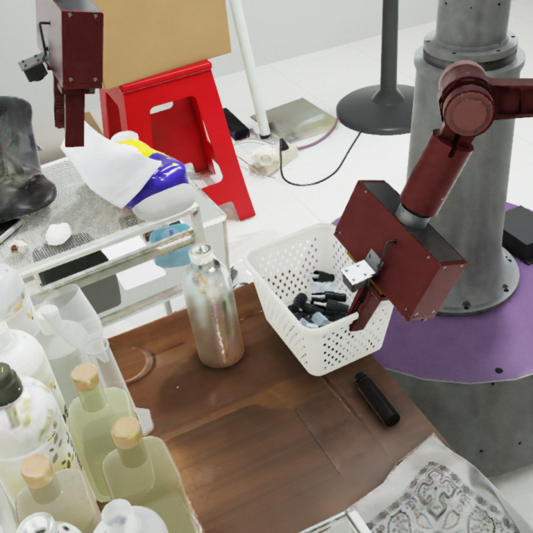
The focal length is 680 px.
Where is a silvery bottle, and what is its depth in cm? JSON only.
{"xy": [214, 307], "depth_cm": 91.3}
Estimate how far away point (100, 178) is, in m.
0.977
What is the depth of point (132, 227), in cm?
100.6
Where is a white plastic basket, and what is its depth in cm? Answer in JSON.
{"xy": [276, 305], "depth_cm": 90.6}
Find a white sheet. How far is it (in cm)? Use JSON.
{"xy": [112, 172], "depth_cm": 98.3}
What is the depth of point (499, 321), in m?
1.152
